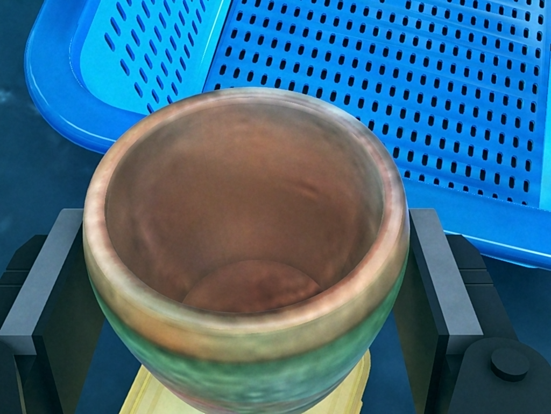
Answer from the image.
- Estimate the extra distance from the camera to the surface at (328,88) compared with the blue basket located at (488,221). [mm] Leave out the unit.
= 131
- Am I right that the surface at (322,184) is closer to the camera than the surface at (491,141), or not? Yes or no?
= yes
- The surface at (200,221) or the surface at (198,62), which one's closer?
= surface at (200,221)
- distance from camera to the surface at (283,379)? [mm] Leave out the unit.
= 104
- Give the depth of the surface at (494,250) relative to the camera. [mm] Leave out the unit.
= 206
